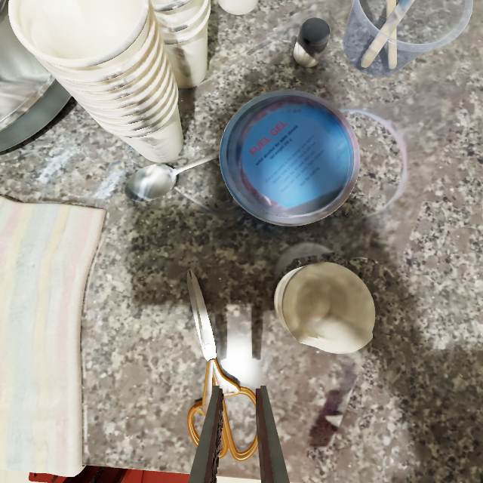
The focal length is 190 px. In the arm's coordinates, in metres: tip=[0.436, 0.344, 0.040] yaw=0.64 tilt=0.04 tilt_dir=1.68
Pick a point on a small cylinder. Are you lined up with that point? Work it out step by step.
Small cylinder: at (312, 35)
Where the gripper would land: (239, 369)
Offset right in the picture: about 0.062 m
Offset up in the picture: about 0.276 m
Picture right, in the arm's axes = (cos(yaw), sin(yaw)) = (cos(0.64), sin(0.64)) = (0.802, 0.597)
Picture up, in the arm's axes = (-sin(yaw), cos(yaw)) = (-0.597, 0.802)
Move = offset right * picture right + offset up * picture up = 0.062 * (0.802, 0.597) + 0.276 * (-0.597, 0.802) = (-0.115, 0.258) m
Goal = tip + move = (0.436, 0.344) + (-0.115, 0.258) = (0.321, 0.602) m
Distance to move = sqrt((-0.115)^2 + 0.258^2) = 0.282 m
Lined up (within 0.02 m)? 0.282 >= 0.02, so no
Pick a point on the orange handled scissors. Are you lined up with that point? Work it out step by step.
Orange handled scissors: at (229, 389)
Where the gripper would land: (239, 369)
Offset right in the picture: about -0.008 m
Offset up in the picture: about -0.011 m
Picture right, in the arm's axes = (cos(yaw), sin(yaw)) = (cos(0.64), sin(0.64)) = (0.802, 0.597)
Picture up, in the arm's axes = (-sin(yaw), cos(yaw)) = (-0.597, 0.802)
Move = offset right * picture right + offset up * picture up = -0.008 * (0.802, 0.597) + (-0.011) * (-0.597, 0.802) = (0.000, -0.014) m
Goal = tip + move = (0.436, 0.344) + (0.000, -0.014) = (0.436, 0.330) m
Distance to move = sqrt(0.000^2 + (-0.014)^2) = 0.014 m
Lined up (within 0.02 m)? 0.014 < 0.02, so yes
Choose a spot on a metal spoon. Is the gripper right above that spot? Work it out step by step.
Metal spoon: at (161, 180)
Where the gripper would land: (239, 369)
Offset right in the picture: about -0.066 m
Offset up in the picture: about 0.155 m
Picture right, in the arm's axes = (cos(yaw), sin(yaw)) = (cos(0.64), sin(0.64)) = (0.802, 0.597)
Picture up, in the arm's axes = (-sin(yaw), cos(yaw)) = (-0.597, 0.802)
Move = offset right * picture right + offset up * picture up = -0.066 * (0.802, 0.597) + 0.155 * (-0.597, 0.802) = (-0.145, 0.085) m
Goal = tip + move = (0.436, 0.344) + (-0.145, 0.085) = (0.291, 0.429) m
Distance to move = sqrt((-0.145)^2 + 0.085^2) = 0.168 m
Lined up (within 0.02 m)? 0.168 >= 0.02, so no
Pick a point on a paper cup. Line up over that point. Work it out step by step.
Paper cup: at (339, 325)
Where the gripper would land: (239, 369)
Offset right in the picture: about 0.073 m
Offset up in the picture: about 0.040 m
Picture right, in the arm's axes = (cos(yaw), sin(yaw)) = (cos(0.64), sin(0.64)) = (0.802, 0.597)
Picture up, in the arm's axes = (-sin(yaw), cos(yaw)) = (-0.597, 0.802)
Move = offset right * picture right + offset up * picture up = 0.073 * (0.802, 0.597) + 0.040 * (-0.597, 0.802) = (0.035, 0.076) m
Goal = tip + move = (0.436, 0.344) + (0.035, 0.076) = (0.471, 0.420) m
Distance to move = sqrt(0.035^2 + 0.076^2) = 0.084 m
Already lined up (within 0.02 m)? 0.084 >= 0.02, so no
